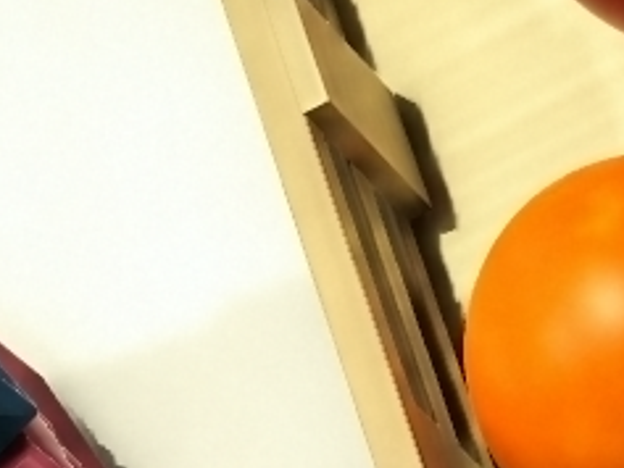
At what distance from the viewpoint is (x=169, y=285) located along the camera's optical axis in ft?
3.024

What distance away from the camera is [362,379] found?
2.709 ft

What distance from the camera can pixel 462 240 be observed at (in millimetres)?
888

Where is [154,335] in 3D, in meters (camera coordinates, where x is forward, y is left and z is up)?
(0.918, 0.032, -0.021)

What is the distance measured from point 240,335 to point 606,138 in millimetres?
86

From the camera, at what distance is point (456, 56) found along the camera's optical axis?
2.979 ft

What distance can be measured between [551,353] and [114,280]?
16.1 centimetres

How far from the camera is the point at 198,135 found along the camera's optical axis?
93.5cm

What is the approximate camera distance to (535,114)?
2.931 ft

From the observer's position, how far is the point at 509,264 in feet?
2.638

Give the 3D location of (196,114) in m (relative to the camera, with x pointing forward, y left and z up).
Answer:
(0.938, 0.024, 0.025)

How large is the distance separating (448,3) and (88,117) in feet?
0.280

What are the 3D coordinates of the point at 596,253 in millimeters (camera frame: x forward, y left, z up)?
(791, -50, -3)

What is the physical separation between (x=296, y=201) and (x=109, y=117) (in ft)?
0.351

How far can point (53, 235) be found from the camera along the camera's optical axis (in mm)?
940

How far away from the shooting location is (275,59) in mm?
866

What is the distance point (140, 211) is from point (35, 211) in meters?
0.025
